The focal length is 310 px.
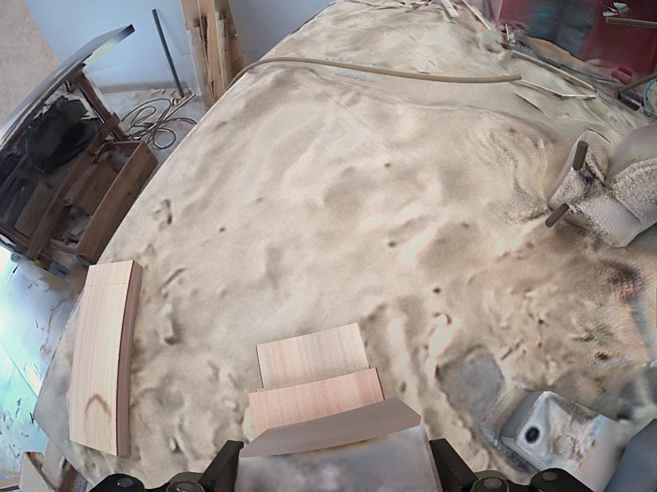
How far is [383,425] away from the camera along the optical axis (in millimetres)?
96

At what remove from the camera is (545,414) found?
165mm

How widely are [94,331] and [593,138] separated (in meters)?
0.498

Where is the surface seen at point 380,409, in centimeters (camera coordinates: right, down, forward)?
(2.3, 7.4, 12.5)

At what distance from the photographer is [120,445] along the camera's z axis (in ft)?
0.618

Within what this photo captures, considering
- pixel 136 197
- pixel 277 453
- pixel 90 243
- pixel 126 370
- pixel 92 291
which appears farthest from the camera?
pixel 136 197

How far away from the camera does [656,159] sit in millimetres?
124

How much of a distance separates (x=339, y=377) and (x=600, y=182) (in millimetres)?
252

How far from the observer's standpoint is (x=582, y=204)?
0.196 meters

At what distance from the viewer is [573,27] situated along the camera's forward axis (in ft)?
1.153

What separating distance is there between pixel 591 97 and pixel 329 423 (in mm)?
597

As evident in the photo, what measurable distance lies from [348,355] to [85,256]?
64.65 inches

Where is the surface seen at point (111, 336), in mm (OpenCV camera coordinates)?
(-207, 87, 234)

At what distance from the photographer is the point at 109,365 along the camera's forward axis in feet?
0.723

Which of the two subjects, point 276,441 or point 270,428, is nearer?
point 276,441

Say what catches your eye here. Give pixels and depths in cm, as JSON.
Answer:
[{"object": "wooden block", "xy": [95, 272], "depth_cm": 27.0}]

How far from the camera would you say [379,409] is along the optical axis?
0.124 m

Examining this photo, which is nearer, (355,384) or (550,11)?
(355,384)
